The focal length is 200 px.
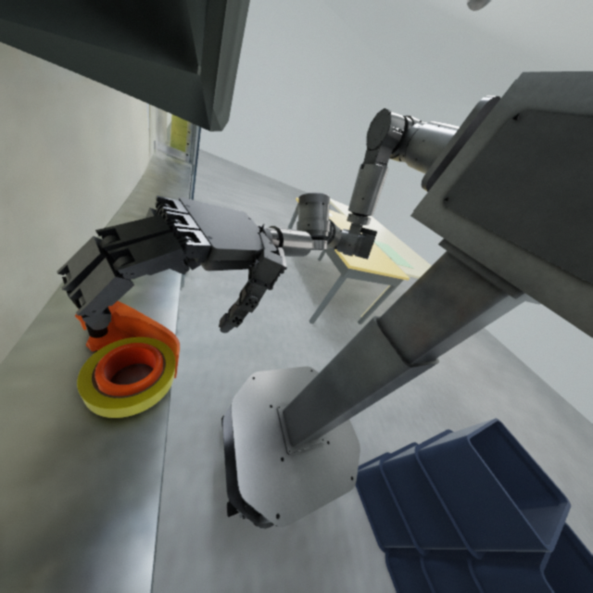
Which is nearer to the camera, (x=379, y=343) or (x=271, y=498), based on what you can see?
(x=379, y=343)

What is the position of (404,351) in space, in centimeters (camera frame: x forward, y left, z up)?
(43.3, -23.3, -11.9)

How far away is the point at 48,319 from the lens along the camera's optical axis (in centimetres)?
31.5

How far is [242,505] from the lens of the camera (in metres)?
0.748

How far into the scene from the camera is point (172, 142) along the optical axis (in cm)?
111.6

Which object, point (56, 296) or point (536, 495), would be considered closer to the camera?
point (56, 296)

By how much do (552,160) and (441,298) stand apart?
0.223m

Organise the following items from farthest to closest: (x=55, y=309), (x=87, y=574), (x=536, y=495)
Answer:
(x=536, y=495) → (x=55, y=309) → (x=87, y=574)

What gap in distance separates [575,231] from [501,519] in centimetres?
98.1

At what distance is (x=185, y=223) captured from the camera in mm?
222

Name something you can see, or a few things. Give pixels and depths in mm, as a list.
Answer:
- yellow tape roll (87, 394): 243 mm

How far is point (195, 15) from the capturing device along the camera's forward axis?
0.435 ft

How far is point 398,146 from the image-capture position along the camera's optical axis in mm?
519

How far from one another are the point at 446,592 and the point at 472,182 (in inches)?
56.18

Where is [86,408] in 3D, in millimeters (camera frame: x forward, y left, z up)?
(262, 273, -145)

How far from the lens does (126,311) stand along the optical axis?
29.8 cm

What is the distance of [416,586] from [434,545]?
0.238m

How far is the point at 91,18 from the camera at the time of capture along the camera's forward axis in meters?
0.021
